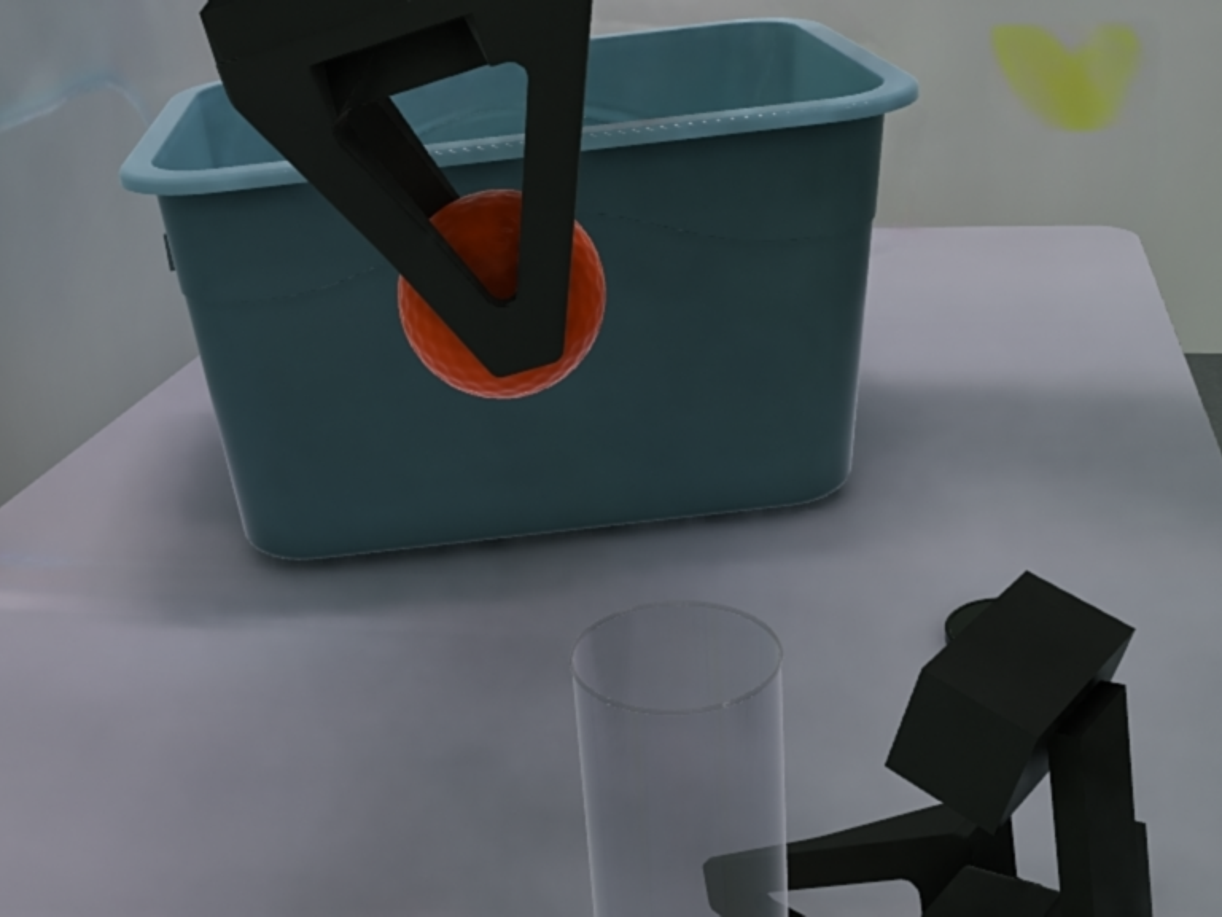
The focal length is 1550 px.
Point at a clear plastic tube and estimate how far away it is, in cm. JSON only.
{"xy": [681, 833], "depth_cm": 32.8}
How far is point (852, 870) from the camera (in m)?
0.359
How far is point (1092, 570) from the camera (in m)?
0.615
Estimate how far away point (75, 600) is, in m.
0.683
